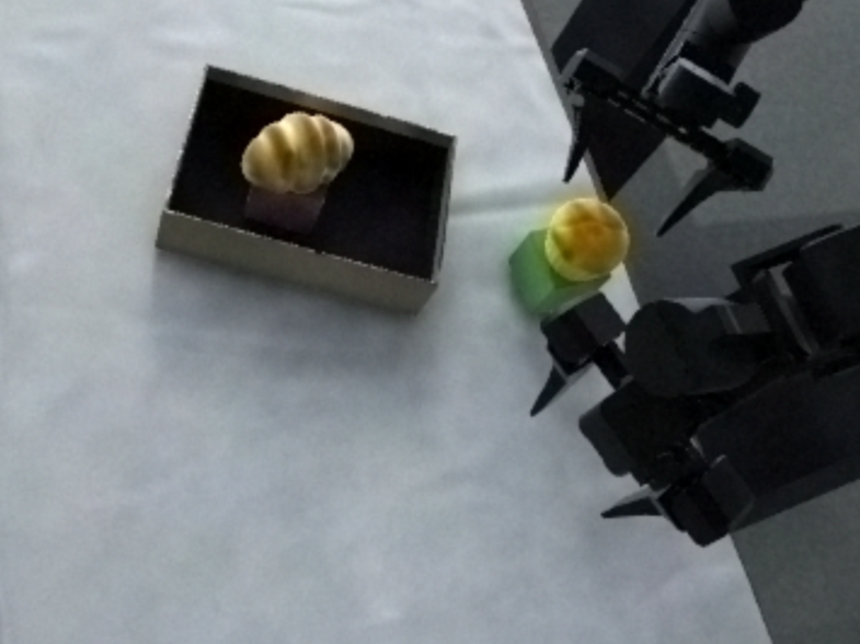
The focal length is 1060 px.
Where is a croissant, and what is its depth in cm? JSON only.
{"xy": [291, 165], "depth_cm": 86.8}
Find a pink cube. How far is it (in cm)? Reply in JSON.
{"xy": [287, 207], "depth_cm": 92.3}
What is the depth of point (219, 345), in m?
0.89
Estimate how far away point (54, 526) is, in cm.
79.2
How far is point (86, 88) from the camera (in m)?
0.98
